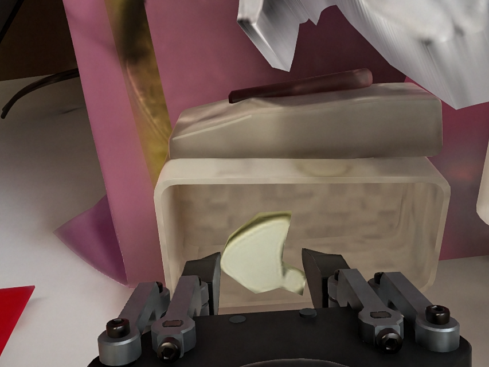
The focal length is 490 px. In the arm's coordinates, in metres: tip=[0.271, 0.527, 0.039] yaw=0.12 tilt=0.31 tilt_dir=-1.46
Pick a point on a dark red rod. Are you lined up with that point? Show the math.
Dark red rod: at (290, 86)
Where the gripper would land: (256, 200)
Offset right in the image ≈ 0.018 m
Offset up in the image ≈ 0.068 m
Image right, in the arm's axes = (cos(yaw), sin(yaw)) = (cos(0.12), sin(0.12)) = (0.993, 0.120)
Image up, in the arm's axes = (-sin(yaw), cos(yaw)) = (-0.120, 0.993)
Move = offset right * image right + offset up * image up = 0.018 * (0.993, 0.120) + 0.068 * (-0.120, 0.993) = (0.010, 0.070) m
New position = tip + move = (0.271, 0.527) + (0.010, 0.070) = (0.281, 0.597) m
Length of the move = sqrt(0.010^2 + 0.070^2) = 0.071 m
Lined up (within 0.02 m)? 0.071 >= 0.02, so no
